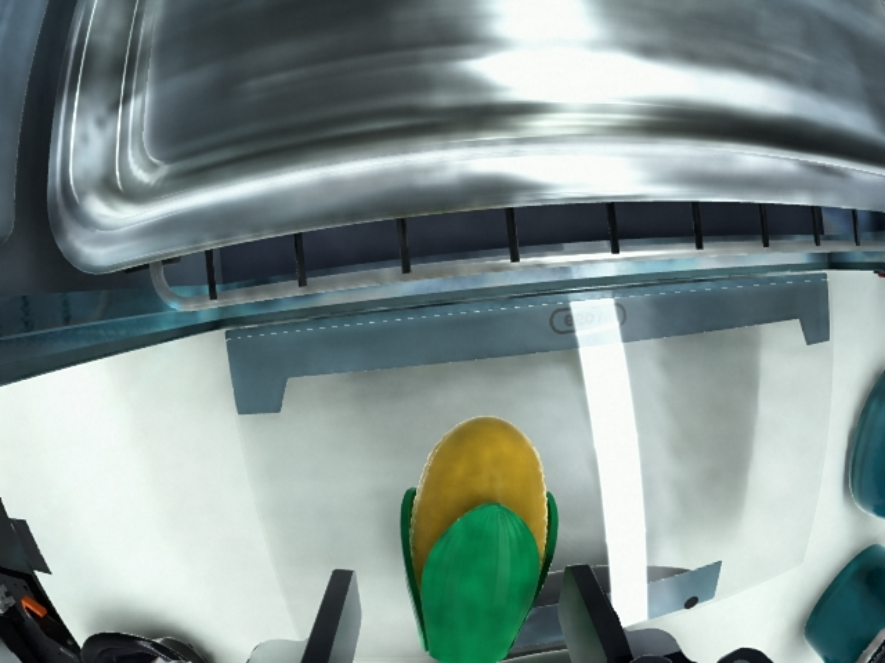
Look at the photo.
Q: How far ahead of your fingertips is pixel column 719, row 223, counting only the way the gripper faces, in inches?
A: Estimated 1.5 in.
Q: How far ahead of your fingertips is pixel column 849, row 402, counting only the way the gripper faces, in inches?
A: Estimated 2.9 in.
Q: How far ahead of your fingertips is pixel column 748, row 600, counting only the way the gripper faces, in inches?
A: Estimated 2.9 in.
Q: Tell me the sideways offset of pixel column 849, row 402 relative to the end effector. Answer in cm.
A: From here, 24.8 cm to the right.
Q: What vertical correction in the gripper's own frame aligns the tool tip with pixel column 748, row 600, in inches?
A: The gripper's vertical error to pixel column 748, row 600, expressed in its own frame, is 4.6 in down.
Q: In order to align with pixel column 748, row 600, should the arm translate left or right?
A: Pixel column 748, row 600? right.
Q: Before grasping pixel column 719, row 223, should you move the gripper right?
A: Yes.
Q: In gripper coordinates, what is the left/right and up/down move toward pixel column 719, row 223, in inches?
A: The gripper should go 3.8 in to the right and 4.3 in up.
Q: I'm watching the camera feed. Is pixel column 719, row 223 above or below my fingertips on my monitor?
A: Pixel column 719, row 223 appears above the fingertips in the image.
